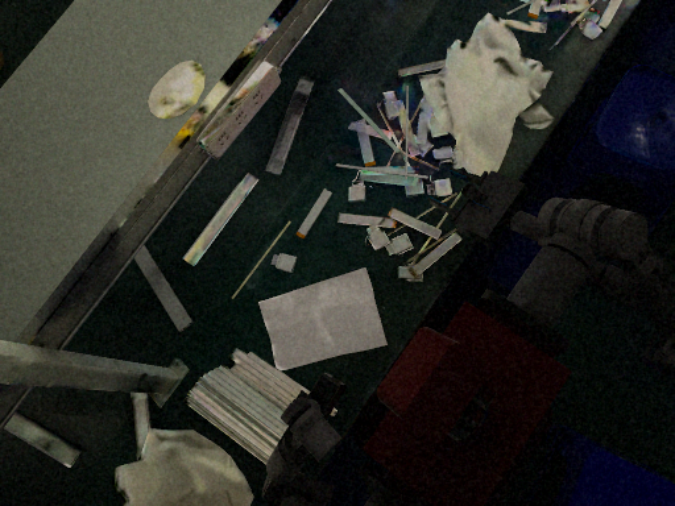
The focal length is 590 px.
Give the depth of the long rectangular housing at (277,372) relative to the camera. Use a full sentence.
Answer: The depth at the long rectangular housing at (277,372) is 1.35 m.
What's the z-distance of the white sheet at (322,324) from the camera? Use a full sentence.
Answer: The white sheet at (322,324) appears at a camera distance of 1.40 m.
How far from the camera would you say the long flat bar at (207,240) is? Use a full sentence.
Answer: The long flat bar at (207,240) has a depth from the camera of 1.50 m.
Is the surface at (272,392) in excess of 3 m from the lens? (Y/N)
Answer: N
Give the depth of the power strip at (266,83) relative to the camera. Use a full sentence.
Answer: In camera coordinates, the power strip at (266,83) has a depth of 1.03 m.
